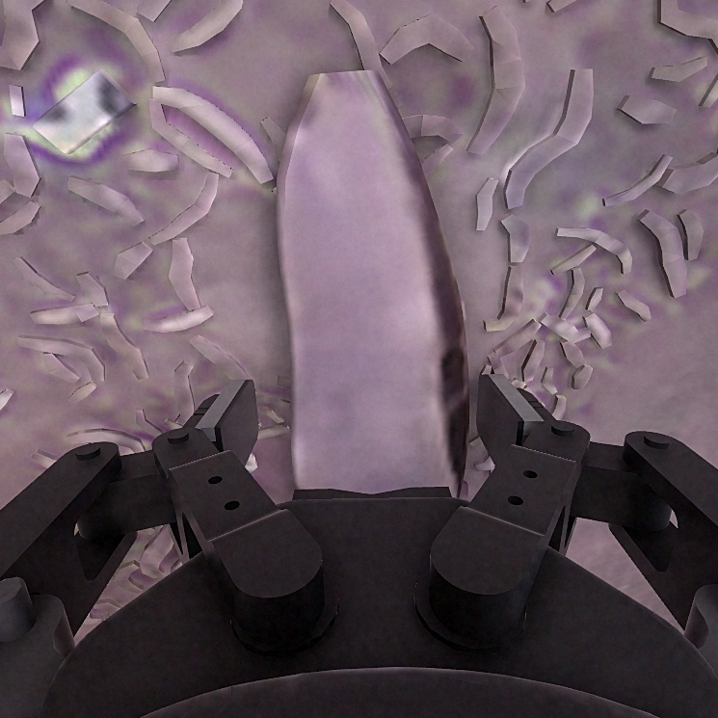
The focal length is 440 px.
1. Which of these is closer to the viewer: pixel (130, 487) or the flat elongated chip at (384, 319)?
Weighing pixel (130, 487) against the flat elongated chip at (384, 319) for camera distance, the nearer is pixel (130, 487).
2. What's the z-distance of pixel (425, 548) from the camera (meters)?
The scene depth at pixel (425, 548) is 0.072 m.
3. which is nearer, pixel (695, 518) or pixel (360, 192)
Between pixel (695, 518) and pixel (360, 192), the one closer to the camera is pixel (695, 518).
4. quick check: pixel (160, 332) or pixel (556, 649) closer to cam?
Pixel (160, 332) and pixel (556, 649) differ in depth, and the closer of them is pixel (556, 649).
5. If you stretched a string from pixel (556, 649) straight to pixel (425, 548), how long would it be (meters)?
The vector from pixel (556, 649) to pixel (425, 548) has a length of 0.022 m.
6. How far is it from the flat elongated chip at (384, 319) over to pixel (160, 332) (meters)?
Going straight from the flat elongated chip at (384, 319) to pixel (160, 332) covers 0.074 m.
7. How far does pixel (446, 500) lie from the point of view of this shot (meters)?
The scene depth at pixel (446, 500) is 0.083 m.
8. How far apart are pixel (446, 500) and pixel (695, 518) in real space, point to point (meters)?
The distance separating pixel (446, 500) and pixel (695, 518) is roughly 0.043 m.
